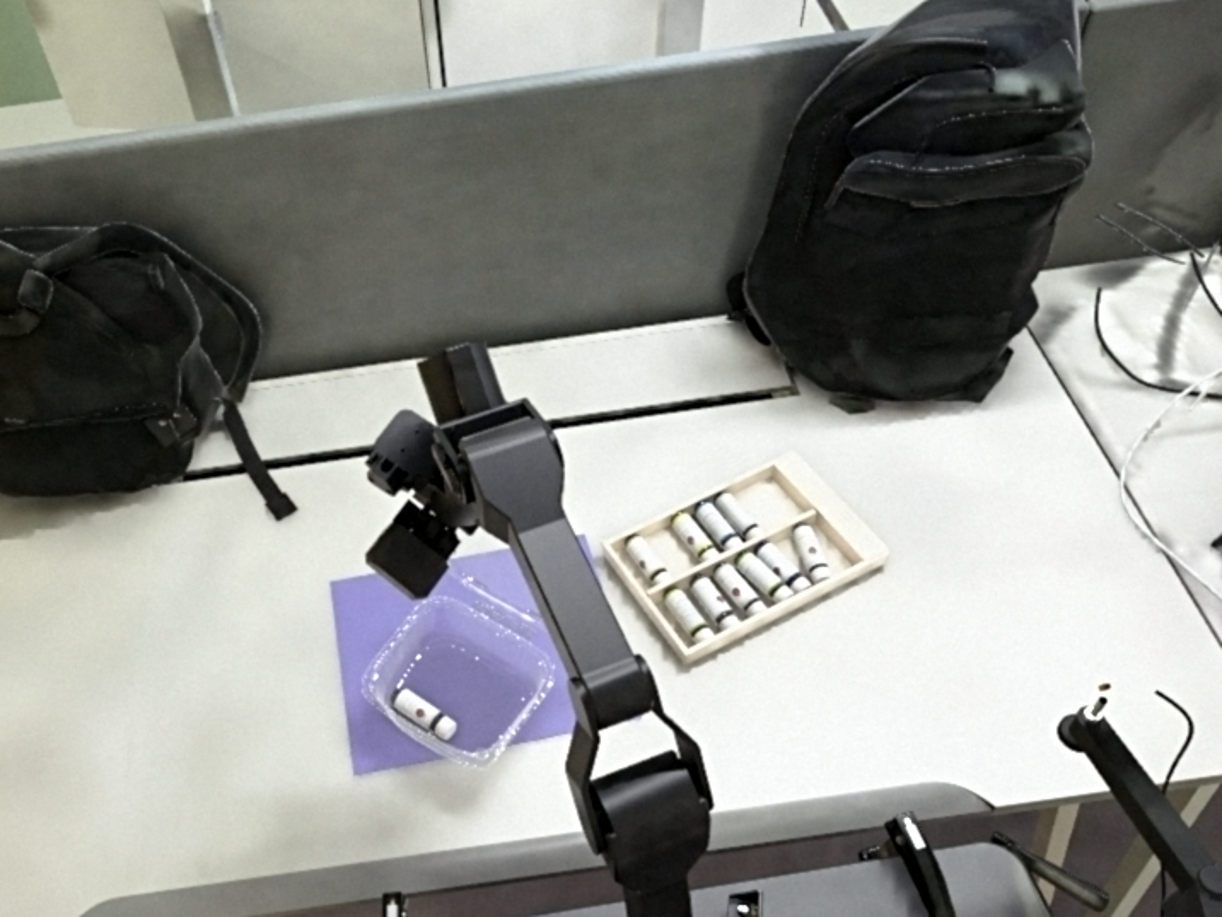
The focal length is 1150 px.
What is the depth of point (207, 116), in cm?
175.4
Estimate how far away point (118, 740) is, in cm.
131.8
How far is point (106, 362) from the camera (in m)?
1.38
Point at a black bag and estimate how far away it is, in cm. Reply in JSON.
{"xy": [927, 210], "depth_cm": 136.7}
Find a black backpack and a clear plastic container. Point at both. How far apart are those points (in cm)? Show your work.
Black backpack: at (36, 337), depth ≈ 133.5 cm
Clear plastic container: at (451, 677), depth ≈ 132.7 cm
Gap across the image ≈ 62.1 cm
Depth gap = 133.5 − 132.7 = 0.8 cm
Total distance = √(gap across the image² + depth gap²) = √(62.1² + 0.8²) = 62.1 cm
